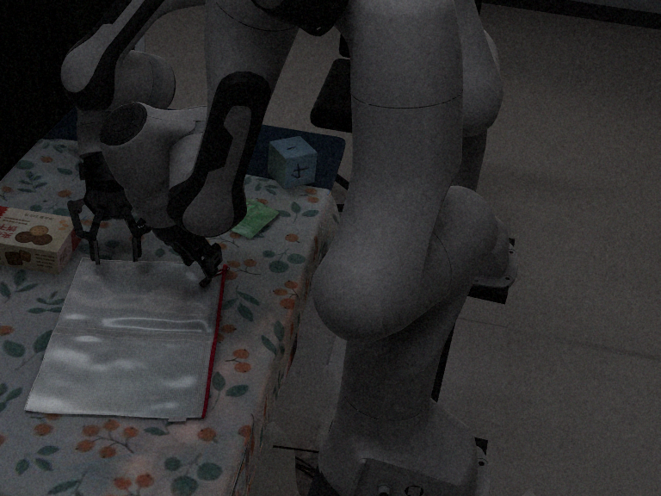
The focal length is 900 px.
In camera coordinates, the zipper pouch @ x=133, y=311 has a depth of 1.38m.
The camera's distance to the blue cube block @ x=300, y=170 comes out to 1.70m.
Seen from the camera, the spot at pixel x=244, y=166 lies at a depth of 1.07m.
From the camera, the spot at pixel x=198, y=256 is more distant than the spot at pixel x=427, y=58 by 0.53m.
The estimated depth of the spot at pixel x=125, y=76 from the camera is 1.30m.
